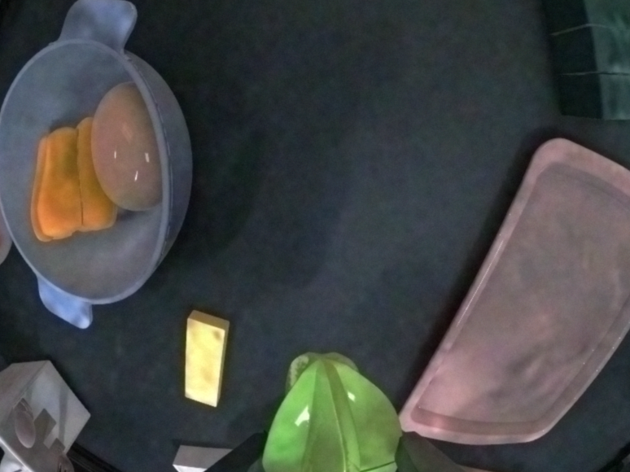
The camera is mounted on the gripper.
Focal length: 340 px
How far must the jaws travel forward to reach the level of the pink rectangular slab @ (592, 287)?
8.8 cm.
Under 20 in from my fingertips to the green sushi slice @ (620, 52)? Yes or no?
Yes.
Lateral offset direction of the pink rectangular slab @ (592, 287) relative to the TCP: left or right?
Right.
